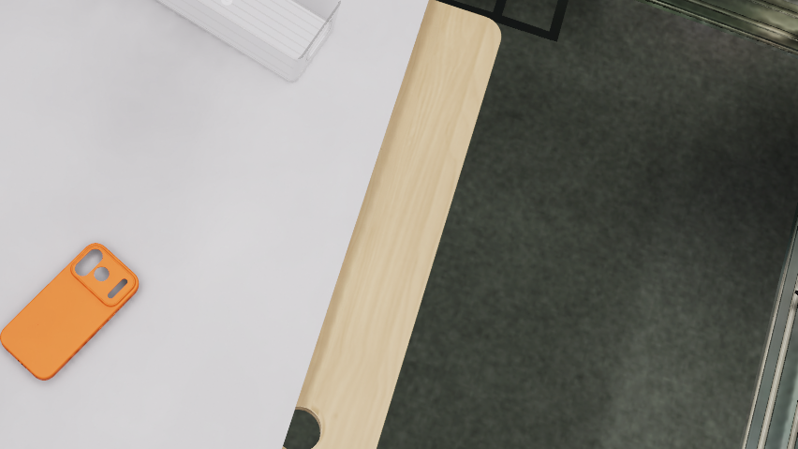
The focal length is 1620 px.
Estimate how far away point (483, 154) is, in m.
2.602
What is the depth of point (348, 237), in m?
1.837
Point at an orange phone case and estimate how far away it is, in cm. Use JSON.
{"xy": [54, 316], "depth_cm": 175.9}
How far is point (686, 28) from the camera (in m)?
2.726
